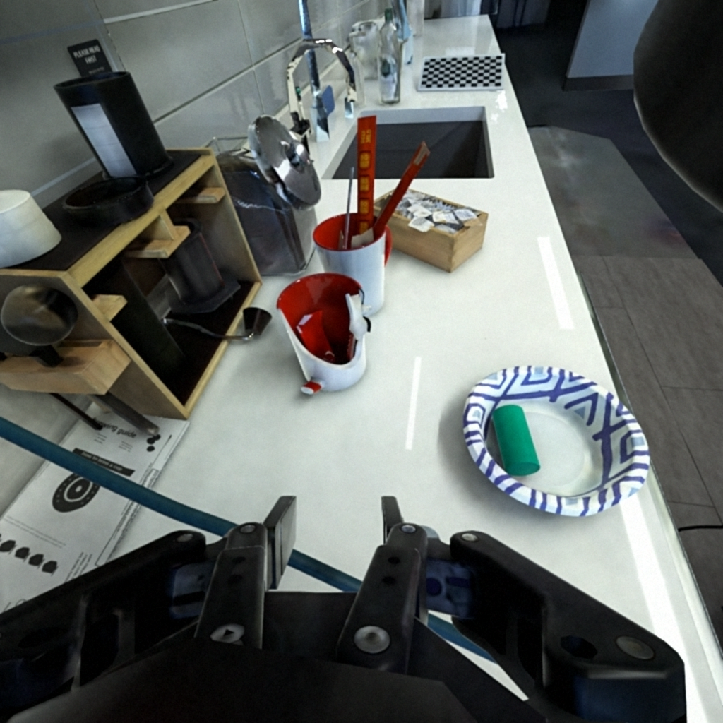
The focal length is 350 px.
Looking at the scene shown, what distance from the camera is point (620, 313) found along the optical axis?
165.3 cm

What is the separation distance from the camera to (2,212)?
257 millimetres

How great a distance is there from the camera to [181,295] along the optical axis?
18.94 inches

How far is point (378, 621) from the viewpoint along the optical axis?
0.216ft

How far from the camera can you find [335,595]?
86mm

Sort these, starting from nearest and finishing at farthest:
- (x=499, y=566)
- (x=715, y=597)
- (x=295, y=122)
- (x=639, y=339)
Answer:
1. (x=499, y=566)
2. (x=295, y=122)
3. (x=715, y=597)
4. (x=639, y=339)

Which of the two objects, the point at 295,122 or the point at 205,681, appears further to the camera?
the point at 295,122

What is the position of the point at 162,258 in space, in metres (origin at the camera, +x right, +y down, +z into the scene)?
(-0.247, -0.127, 0.437)

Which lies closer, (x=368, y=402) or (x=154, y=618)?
(x=154, y=618)

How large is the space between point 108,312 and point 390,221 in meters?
0.418

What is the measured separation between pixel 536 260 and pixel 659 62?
61.3 cm

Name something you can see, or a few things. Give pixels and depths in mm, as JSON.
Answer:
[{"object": "coffee press chamber", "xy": [200, 297], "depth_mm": 479}, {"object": "black canister", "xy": [126, 147], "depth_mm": 350}, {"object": "round black lid", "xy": [117, 193], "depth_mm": 350}, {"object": "green cylinder", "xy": [510, 426], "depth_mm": 332}, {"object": "clear bottle", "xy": [389, 40], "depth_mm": 1048}]

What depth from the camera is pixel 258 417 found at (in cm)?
40.0

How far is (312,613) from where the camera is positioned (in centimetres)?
7.8

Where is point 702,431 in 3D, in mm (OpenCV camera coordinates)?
(1204, 248, 1245)

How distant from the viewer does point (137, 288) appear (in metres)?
0.367

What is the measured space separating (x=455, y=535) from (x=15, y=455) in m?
0.452

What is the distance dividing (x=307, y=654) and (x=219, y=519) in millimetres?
139
